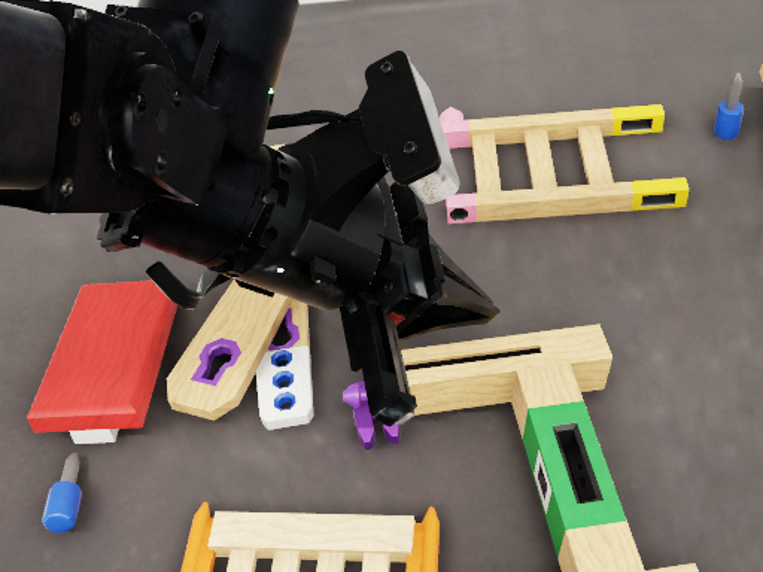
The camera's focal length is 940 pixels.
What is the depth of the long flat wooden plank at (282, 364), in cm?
58.3
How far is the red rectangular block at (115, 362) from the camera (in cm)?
60.0
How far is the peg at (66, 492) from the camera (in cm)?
51.3
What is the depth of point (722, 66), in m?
0.732
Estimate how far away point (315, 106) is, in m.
0.750
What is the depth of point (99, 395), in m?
0.533
